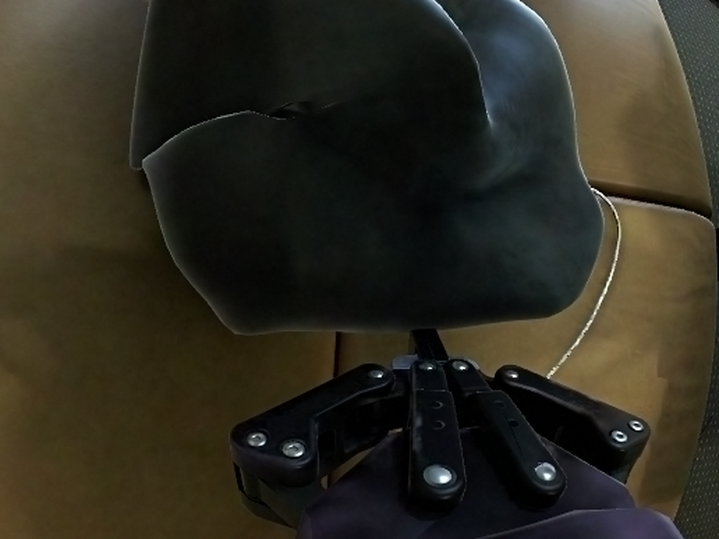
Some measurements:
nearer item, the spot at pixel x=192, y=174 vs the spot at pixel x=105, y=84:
spot at pixel x=192, y=174
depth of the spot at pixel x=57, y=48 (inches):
3
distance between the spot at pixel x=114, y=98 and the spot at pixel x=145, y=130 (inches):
2
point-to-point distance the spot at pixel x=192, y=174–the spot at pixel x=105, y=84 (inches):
3
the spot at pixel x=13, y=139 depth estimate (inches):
3
